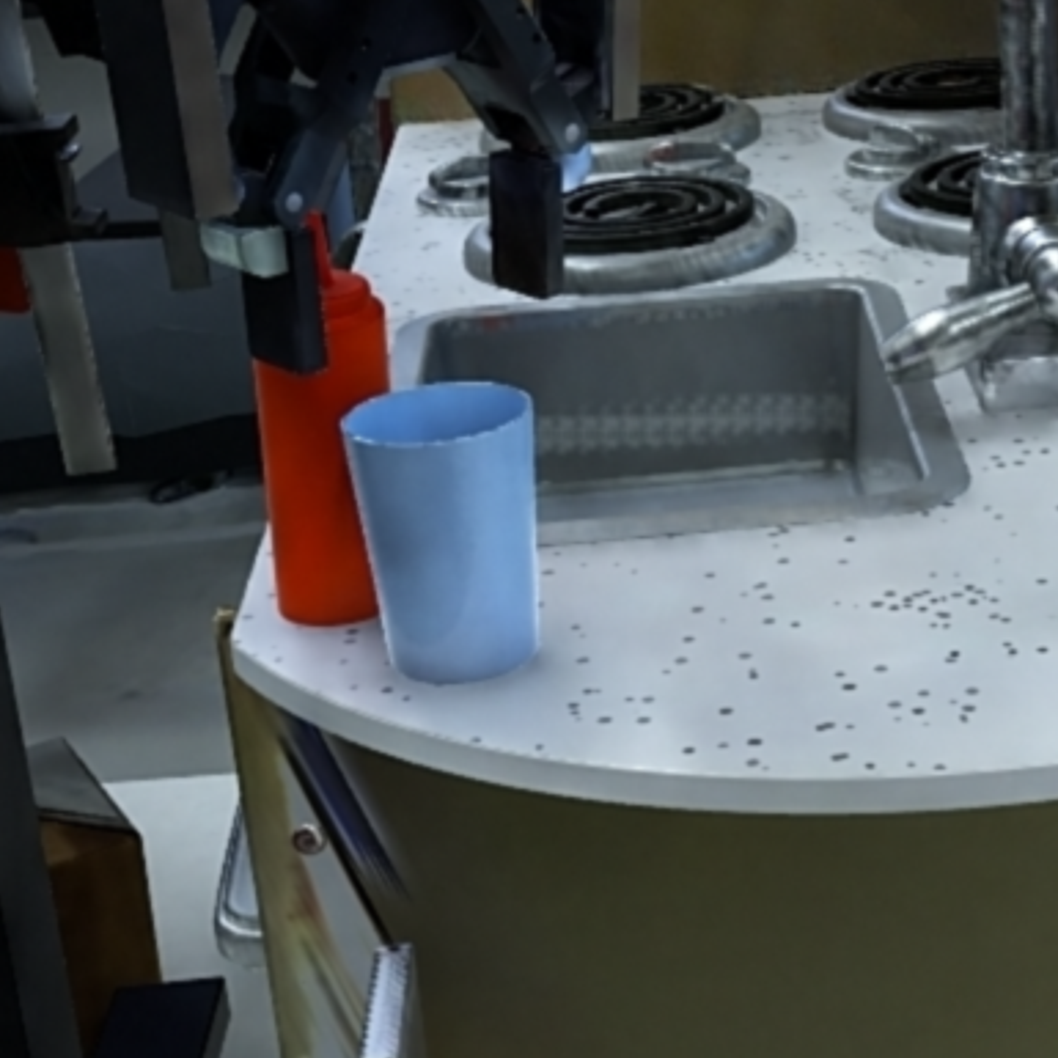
Q: What's the end-to-end length of the blue cup at pixel column 476, row 529?
A: 3.1 in.
Q: From this photo, how wide is the blue cup at pixel column 476, row 529?
A: 1.7 in.
Q: Which one is farther, camera-wise: the blue cup at pixel column 476, row 529 or the faucet handle at pixel column 938, row 339?
A: The faucet handle.
